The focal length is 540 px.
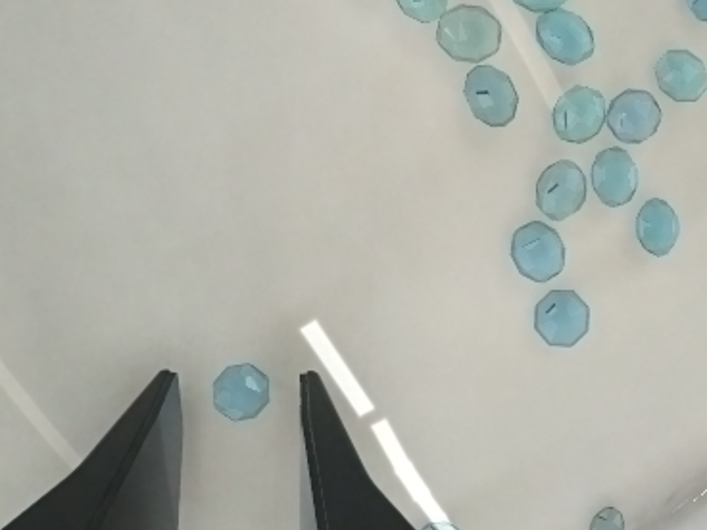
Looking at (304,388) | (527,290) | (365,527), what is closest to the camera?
(365,527)

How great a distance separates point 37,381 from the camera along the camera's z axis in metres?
0.096

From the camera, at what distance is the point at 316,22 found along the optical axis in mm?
86

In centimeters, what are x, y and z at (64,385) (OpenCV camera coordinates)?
(-5.8, 2.4, 9.7)

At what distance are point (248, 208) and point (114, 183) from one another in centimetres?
2.5

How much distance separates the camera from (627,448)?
0.114m

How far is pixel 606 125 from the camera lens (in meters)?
0.095

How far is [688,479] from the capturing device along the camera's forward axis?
120 millimetres

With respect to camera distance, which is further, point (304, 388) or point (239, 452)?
point (239, 452)

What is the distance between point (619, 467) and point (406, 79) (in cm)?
10.0

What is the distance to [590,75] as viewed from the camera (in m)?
0.092

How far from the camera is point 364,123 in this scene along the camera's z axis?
0.091 meters

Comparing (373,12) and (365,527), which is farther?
(373,12)

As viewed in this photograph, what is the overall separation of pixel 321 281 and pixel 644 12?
0.083 meters

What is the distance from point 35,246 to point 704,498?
17.3 centimetres

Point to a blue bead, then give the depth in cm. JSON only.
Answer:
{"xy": [561, 319], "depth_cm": 9.4}

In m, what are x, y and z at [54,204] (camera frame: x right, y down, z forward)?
(-0.054, -0.012, 0.088)

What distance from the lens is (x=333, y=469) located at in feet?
0.191
